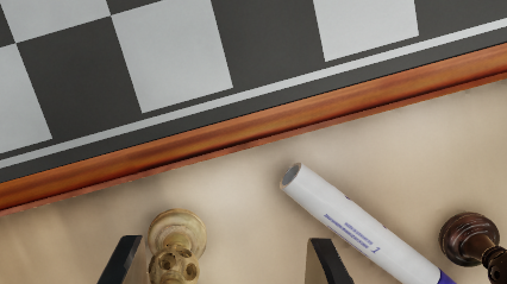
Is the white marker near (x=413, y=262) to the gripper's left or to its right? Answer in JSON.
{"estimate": "right"}
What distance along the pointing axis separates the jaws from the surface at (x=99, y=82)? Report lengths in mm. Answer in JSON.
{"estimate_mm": 72}
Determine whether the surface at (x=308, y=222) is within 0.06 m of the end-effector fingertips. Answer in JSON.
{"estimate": false}
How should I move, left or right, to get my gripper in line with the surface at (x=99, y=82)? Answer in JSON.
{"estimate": "left"}
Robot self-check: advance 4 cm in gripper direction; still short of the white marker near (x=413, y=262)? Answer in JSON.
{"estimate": true}
